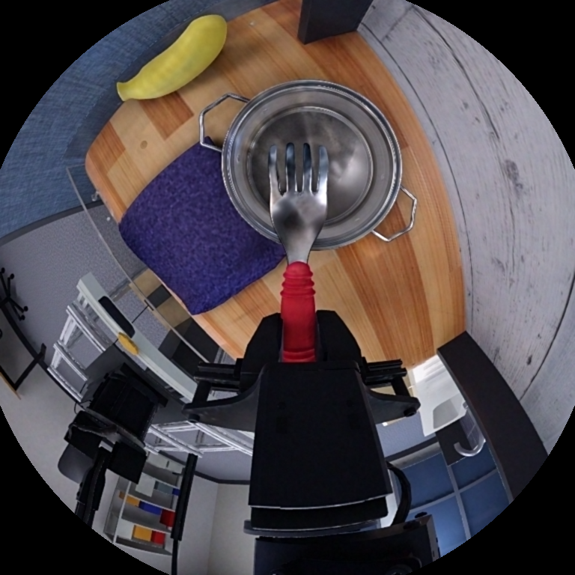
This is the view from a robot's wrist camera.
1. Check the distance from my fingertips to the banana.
~7.2 inches
